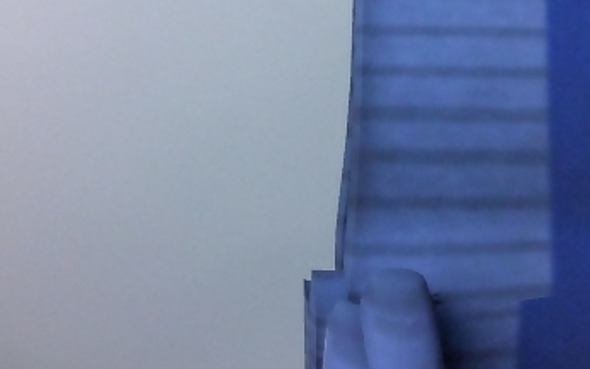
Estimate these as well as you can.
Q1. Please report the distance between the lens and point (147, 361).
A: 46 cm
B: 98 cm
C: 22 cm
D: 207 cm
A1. B

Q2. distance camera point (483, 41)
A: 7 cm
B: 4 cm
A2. A

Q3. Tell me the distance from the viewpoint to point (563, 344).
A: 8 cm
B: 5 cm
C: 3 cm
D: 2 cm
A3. A

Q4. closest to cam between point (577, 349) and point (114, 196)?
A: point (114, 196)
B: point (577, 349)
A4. B

